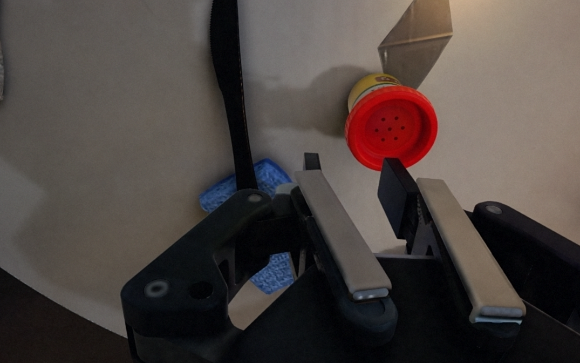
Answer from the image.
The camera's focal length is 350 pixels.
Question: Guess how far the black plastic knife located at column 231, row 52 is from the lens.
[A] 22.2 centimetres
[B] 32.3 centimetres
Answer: A

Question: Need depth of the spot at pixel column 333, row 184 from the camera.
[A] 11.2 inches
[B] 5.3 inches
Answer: A

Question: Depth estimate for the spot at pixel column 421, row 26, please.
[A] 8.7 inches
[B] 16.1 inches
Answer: A

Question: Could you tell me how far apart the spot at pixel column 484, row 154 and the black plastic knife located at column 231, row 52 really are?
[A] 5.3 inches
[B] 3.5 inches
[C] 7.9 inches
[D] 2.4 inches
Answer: C

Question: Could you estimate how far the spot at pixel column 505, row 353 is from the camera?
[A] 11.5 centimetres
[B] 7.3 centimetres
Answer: B

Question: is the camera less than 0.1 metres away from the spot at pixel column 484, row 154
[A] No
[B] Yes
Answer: A

